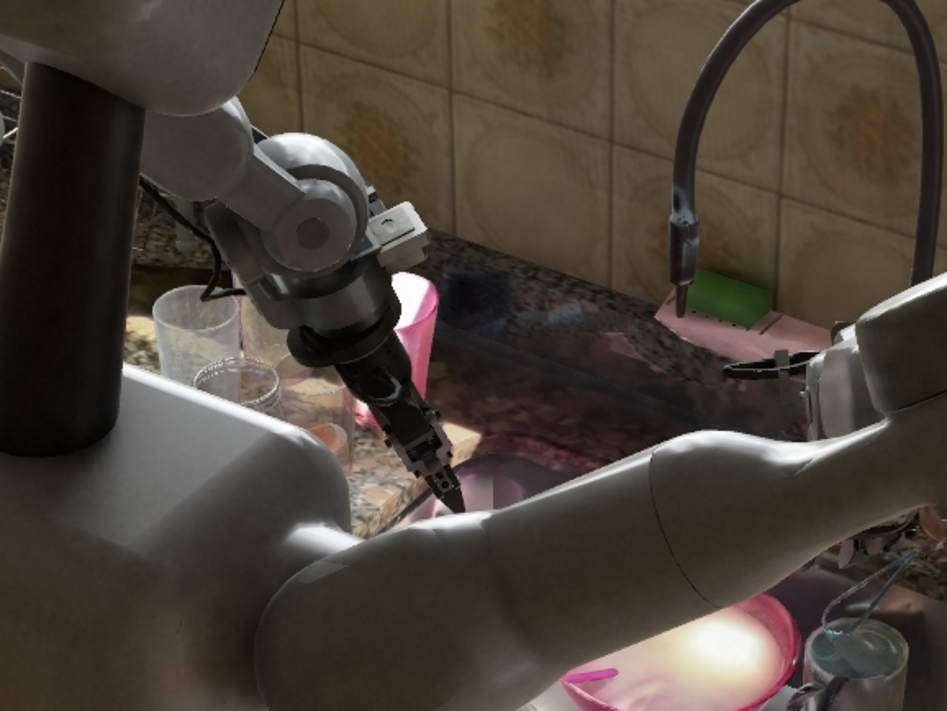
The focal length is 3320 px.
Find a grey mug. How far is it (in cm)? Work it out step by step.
Pixel: (870, 695)
Edge pixels: (803, 675), (902, 709)
Apparent size = sqrt((902 - 803)**2 + (709 - 675)**2) = 105 px
True size ~ 8.0 cm
Distance = focal length * true size / apparent size = 3320 * 8.0 / 105 = 253.0 cm
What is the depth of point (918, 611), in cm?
251.9
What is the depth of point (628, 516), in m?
1.611
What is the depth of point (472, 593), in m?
1.637
